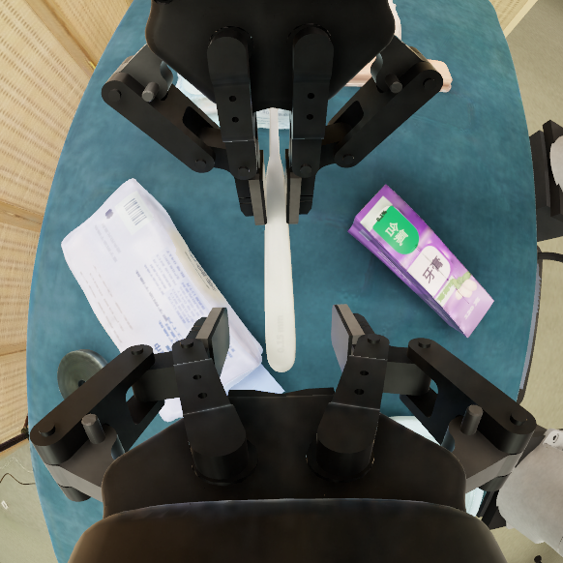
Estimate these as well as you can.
Judging from the image, how far is the white toothbrush at (276, 231) from the purple toothpaste box at (415, 250)?
a: 74.5 cm b: 38.0 cm c: 19.3 cm
Answer:
c
what is distance of the purple toothpaste box at (415, 250) to the camera
a: 29.9 cm b: 65.7 cm c: 13.6 cm d: 6.2 cm
Answer:
a
which one is more distant point (454, 98) or the white toothbrush at (276, 231)
a: the white toothbrush at (276, 231) b: point (454, 98)
Answer:
b
checking depth order, point (127, 286) or point (37, 86) nearer the camera?
a: point (37, 86) b: point (127, 286)
Answer:
b
the camera and point (8, 256) more than 35 cm apart?
a: Yes b: No
Answer:
a
